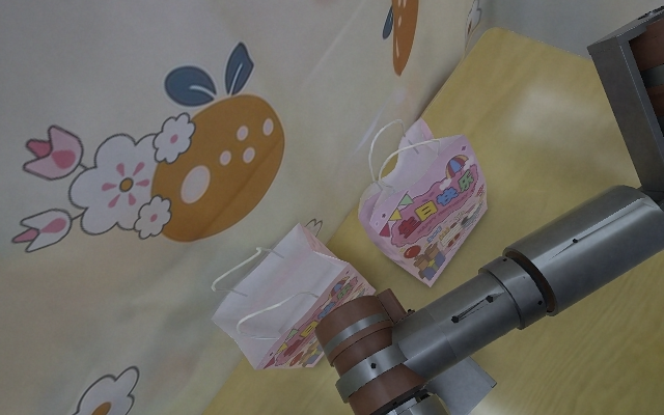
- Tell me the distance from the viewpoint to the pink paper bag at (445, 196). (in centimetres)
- 50.9 cm
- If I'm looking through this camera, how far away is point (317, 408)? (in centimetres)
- 62.8 cm
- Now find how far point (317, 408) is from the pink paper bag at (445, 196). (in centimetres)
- 36.4 cm
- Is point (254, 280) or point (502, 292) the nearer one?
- Point (502, 292)
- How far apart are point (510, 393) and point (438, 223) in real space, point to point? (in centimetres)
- 25.0 cm
